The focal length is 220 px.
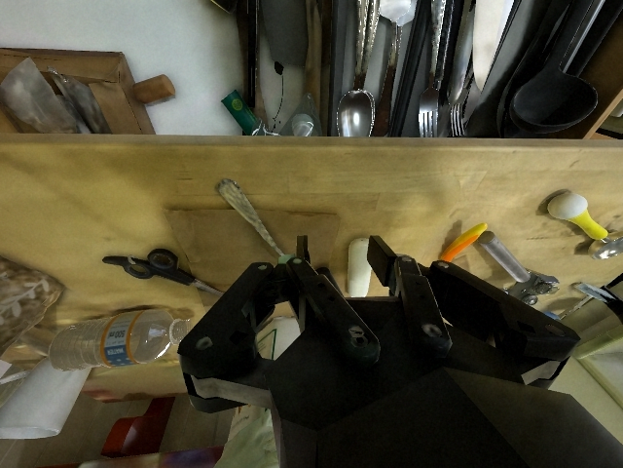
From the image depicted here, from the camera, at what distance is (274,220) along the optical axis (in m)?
0.226

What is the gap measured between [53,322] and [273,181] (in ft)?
1.280

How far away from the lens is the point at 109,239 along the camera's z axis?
22.6cm

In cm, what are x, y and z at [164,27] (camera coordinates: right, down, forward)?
(-17.6, -24.8, 26.5)

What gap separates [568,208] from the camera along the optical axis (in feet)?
0.752

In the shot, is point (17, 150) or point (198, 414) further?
point (198, 414)

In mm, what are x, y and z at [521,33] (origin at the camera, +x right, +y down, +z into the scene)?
(280, -267, 293)

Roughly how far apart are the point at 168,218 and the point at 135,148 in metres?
0.063

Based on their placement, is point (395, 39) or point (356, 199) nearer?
point (356, 199)

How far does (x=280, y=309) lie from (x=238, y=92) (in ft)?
1.067

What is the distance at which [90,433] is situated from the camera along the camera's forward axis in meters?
0.565

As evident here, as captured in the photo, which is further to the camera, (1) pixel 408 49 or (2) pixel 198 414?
(2) pixel 198 414

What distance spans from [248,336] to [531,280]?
1.288 feet

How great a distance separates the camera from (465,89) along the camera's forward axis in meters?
0.322

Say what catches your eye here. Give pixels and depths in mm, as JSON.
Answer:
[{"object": "black ladle", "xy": [557, 107], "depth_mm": 304}, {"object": "grey spatula", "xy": [282, 34], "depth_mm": 274}, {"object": "metal utensil", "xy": [372, 20], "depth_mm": 264}, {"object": "small translucent bag", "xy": [45, 106], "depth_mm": 252}, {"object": "silver utensil", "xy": [463, 52], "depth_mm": 293}]

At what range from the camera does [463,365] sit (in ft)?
0.223

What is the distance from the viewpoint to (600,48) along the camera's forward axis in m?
0.286

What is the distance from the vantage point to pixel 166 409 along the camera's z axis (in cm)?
57.9
